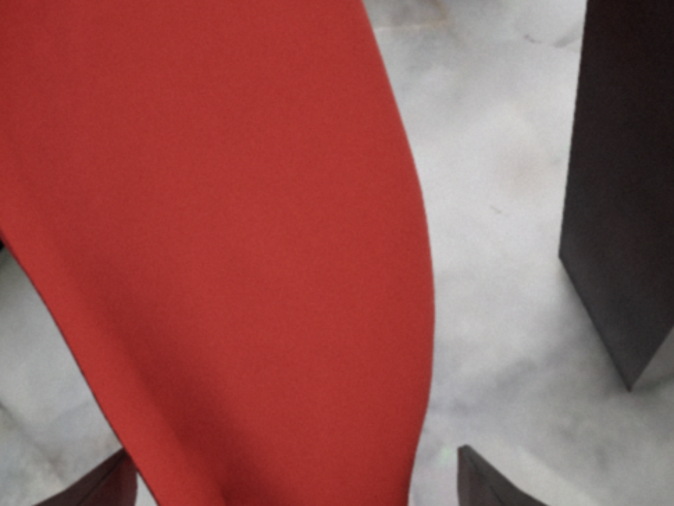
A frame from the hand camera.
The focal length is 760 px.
The estimated depth of the surface at column 120, row 163 from the camera is 13.1 cm.
The camera is separated from the surface at column 423, row 124 by 81.7 cm.
From where the picture was taken, the surface at column 56, row 210 is about 13.2 cm away.
The surface at column 582, row 56 sits 42.8 cm from the camera.
Of the pair the surface at column 523, row 287 and the surface at column 285, row 364, the one farther out is the surface at column 523, row 287.
The surface at column 56, row 210 and the surface at column 523, row 287 are 64.1 cm apart.
The distance from the camera to the surface at column 139, row 355 comes out to 13.7 cm.
